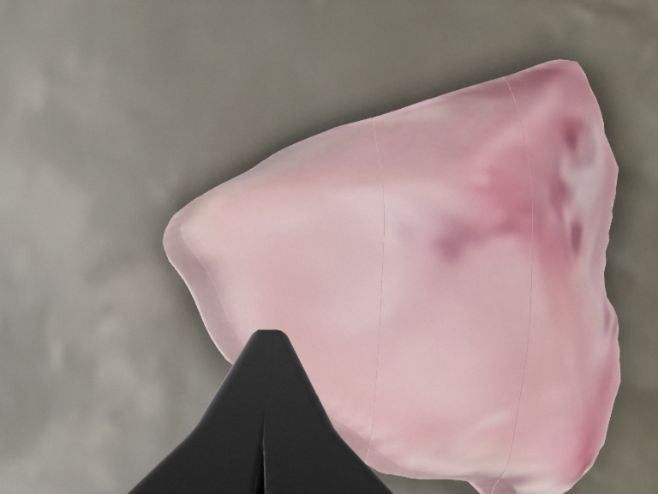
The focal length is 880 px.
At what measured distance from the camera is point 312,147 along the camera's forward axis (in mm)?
184

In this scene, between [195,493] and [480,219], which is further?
[480,219]

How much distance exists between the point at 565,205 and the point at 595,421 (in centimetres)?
4.4

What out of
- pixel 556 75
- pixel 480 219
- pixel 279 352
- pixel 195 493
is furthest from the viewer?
pixel 556 75

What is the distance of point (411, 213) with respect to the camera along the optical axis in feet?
0.528

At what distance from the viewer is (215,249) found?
0.173m

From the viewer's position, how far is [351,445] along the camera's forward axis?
7.50 inches

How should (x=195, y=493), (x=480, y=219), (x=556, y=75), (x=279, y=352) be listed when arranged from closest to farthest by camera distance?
(x=195, y=493) → (x=279, y=352) → (x=480, y=219) → (x=556, y=75)

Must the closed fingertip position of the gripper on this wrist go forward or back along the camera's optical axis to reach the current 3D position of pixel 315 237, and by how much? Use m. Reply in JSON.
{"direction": "forward", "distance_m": 0.035}

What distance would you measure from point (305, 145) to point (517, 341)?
60mm

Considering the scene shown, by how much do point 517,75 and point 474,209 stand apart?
0.041 metres

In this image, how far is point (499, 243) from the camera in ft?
0.527

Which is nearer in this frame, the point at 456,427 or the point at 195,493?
the point at 195,493

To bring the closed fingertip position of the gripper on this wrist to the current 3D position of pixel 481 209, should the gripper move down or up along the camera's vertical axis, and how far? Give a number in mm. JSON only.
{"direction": "up", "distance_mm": 24}

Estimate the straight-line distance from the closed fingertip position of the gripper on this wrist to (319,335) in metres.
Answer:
0.043

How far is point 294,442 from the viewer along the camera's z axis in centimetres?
8.9

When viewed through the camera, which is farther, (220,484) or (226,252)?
(226,252)

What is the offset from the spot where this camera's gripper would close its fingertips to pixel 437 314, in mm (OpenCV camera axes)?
(29, -4, 36)

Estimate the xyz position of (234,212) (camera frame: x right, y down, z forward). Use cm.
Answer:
(-1.8, -0.7, 16.9)

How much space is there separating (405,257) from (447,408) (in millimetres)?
32

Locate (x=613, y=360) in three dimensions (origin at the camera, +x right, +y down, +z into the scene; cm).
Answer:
(5.9, 2.4, 18.7)

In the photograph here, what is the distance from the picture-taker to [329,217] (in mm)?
163

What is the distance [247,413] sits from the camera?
0.096m

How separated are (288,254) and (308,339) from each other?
18 mm

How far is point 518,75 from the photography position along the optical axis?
185mm

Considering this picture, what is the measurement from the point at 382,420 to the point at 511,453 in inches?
1.03

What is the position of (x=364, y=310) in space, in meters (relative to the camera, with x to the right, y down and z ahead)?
(0.007, 0.012, 0.167)
